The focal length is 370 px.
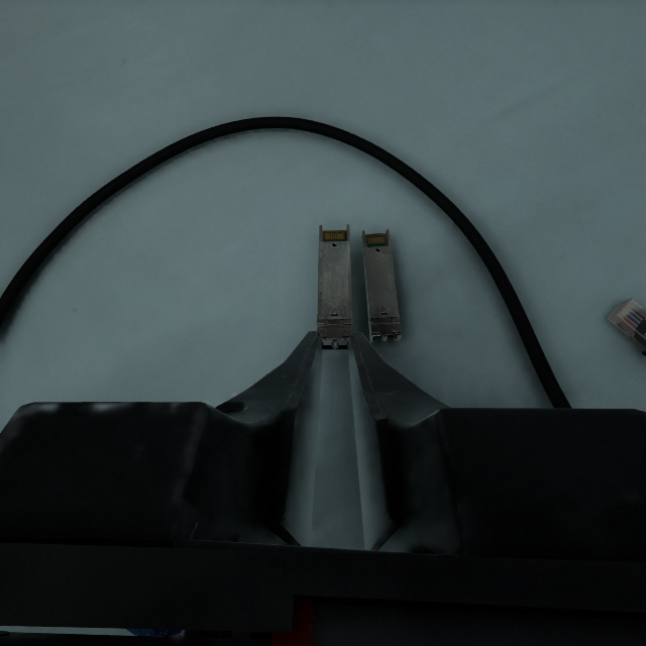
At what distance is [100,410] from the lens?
1.44 inches

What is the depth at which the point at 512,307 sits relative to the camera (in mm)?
171

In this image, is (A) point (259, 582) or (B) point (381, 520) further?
(B) point (381, 520)

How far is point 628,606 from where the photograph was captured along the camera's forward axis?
2.5cm

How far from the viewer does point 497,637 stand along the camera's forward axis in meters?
0.026

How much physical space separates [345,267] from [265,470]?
0.106 metres

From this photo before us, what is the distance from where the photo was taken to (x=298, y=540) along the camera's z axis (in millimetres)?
86

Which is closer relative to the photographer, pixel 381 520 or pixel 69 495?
pixel 69 495

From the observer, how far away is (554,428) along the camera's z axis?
3.4 centimetres

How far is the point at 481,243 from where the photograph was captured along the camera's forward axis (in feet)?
0.597

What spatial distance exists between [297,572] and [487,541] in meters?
0.014

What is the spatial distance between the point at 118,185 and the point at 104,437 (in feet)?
0.703

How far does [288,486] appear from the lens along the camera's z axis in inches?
2.67

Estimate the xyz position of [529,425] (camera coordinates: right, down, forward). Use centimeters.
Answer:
(1.9, 0.9, 3.4)

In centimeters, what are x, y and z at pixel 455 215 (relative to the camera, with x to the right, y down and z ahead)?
(6.7, -5.4, 18.9)
